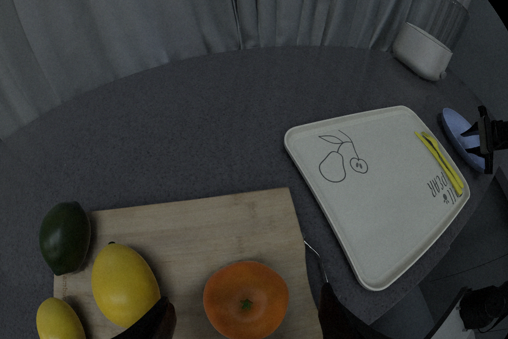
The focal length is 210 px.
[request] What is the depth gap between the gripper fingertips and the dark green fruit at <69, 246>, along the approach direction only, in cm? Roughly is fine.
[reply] 4 cm
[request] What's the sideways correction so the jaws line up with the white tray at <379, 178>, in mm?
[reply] right: 209 mm
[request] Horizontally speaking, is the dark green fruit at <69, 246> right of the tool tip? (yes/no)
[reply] no
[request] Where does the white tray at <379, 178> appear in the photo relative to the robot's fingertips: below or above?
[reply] above
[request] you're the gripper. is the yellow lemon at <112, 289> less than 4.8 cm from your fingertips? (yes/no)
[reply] no
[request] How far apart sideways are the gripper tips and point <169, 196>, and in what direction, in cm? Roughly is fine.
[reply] left: 10 cm
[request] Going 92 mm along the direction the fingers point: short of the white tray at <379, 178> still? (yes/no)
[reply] yes
